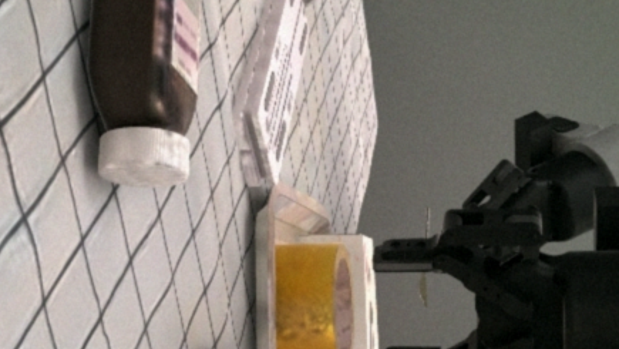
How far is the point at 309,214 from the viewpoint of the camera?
0.910m

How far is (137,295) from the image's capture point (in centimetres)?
54.2

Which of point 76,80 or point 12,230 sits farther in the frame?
point 76,80

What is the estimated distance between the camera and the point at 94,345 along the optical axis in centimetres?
48.5

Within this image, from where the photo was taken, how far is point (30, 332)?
1.382ft

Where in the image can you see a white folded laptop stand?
(255, 123)

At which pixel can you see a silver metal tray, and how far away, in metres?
(288, 202), 0.830 metres

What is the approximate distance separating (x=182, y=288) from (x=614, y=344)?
0.264 m

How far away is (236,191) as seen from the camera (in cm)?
74.5

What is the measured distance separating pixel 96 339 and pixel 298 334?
30.6cm

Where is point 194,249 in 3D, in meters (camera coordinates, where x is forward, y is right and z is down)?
(0.636, -0.066, 0.043)

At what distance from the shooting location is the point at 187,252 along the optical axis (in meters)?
0.624

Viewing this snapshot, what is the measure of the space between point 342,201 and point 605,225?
45.4 centimetres

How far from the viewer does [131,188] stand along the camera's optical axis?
1.770 feet

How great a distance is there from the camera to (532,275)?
0.697 meters

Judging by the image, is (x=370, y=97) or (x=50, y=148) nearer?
(x=50, y=148)

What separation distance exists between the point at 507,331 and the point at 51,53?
1.257ft

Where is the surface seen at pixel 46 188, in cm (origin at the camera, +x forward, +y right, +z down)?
(44.0, -10.5, 0.6)

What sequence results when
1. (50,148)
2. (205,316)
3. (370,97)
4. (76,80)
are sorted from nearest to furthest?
(50,148) → (76,80) → (205,316) → (370,97)
